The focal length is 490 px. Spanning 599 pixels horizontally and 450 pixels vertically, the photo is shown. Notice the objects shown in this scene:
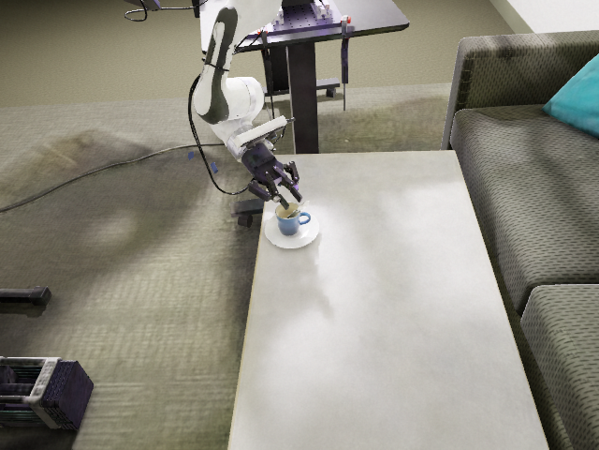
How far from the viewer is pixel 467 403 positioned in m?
0.901

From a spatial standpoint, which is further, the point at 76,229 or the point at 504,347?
the point at 76,229

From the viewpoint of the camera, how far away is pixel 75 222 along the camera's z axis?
2.008 m

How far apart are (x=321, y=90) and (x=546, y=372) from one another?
1973 mm

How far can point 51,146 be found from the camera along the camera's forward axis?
2.436m

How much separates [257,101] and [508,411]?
2.790 feet

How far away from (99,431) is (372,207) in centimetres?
98.1

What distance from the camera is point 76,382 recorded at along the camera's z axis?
1.361 meters

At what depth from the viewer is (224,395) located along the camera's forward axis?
4.650 feet

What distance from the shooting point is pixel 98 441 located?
1.343 metres

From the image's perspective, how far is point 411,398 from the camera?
914mm

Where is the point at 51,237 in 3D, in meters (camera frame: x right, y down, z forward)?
(-0.992, 0.051, 1.951)

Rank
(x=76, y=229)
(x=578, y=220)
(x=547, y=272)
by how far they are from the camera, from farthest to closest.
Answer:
(x=76, y=229) > (x=578, y=220) > (x=547, y=272)

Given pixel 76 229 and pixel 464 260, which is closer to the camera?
pixel 464 260

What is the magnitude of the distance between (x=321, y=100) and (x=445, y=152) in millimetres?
1258

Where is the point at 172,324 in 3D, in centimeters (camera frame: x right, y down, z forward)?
(-41.9, 32.9, 160.8)

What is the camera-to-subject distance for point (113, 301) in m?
1.695

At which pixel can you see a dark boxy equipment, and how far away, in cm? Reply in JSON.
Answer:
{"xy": [58, 383], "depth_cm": 130.6}
